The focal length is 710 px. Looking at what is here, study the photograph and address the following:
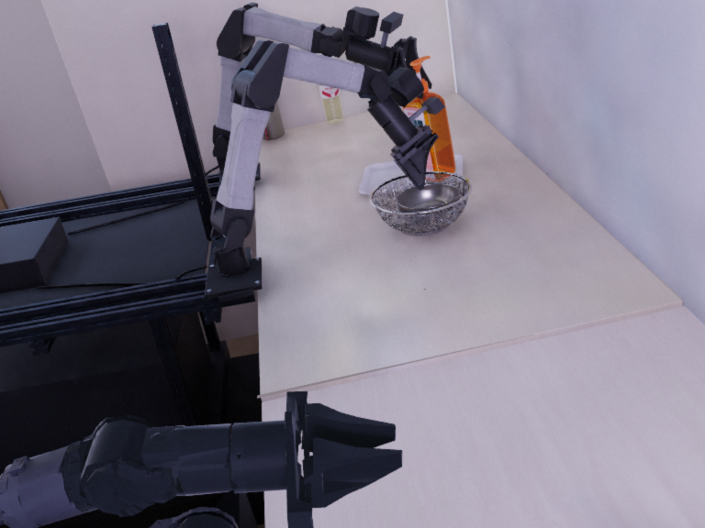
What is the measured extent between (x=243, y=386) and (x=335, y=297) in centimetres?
82.1

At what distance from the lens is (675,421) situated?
92.4 centimetres

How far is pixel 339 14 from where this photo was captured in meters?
2.20

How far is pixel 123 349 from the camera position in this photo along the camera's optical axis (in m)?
1.68

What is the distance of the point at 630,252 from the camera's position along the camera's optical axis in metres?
1.29

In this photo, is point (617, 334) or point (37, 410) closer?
point (617, 334)

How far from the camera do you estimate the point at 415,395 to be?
106.1cm

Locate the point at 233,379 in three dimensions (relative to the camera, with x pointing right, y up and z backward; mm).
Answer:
(-352, -341, -2088)

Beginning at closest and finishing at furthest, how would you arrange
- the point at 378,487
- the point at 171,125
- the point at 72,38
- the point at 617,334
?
1. the point at 378,487
2. the point at 617,334
3. the point at 72,38
4. the point at 171,125

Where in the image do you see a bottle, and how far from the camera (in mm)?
[330, 100], 2255 mm

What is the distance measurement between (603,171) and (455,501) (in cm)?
74.5

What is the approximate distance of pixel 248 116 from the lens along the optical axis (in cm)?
131.4

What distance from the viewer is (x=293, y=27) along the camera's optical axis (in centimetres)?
166.8

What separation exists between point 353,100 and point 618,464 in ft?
5.52

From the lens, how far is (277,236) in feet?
5.32

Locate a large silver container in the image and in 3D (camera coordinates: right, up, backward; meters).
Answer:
[464, 200], at (0.233, 0.132, -1.460)

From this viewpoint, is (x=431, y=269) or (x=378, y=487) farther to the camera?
(x=431, y=269)

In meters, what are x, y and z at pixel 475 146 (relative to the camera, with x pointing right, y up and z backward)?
(0.332, 0.317, -1.897)

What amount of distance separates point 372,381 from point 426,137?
0.62m
